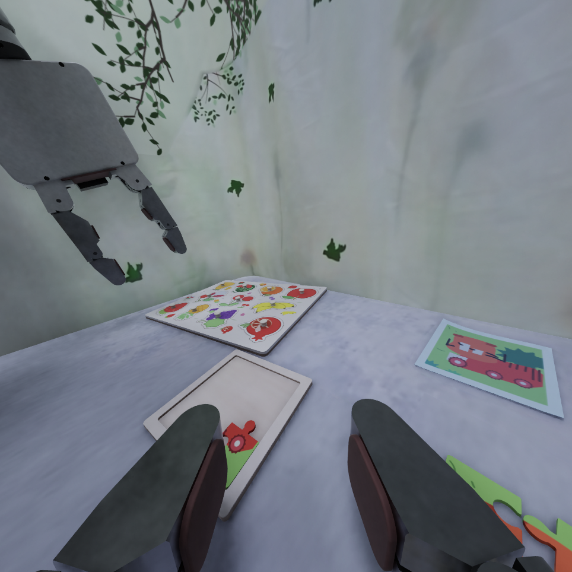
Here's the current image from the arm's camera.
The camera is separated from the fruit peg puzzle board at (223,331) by 28.5 centimeters.
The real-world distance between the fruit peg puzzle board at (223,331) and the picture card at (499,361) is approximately 30.7 centimeters.
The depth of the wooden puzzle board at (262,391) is 18.4 centimeters.
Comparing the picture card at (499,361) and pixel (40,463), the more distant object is the picture card at (499,361).
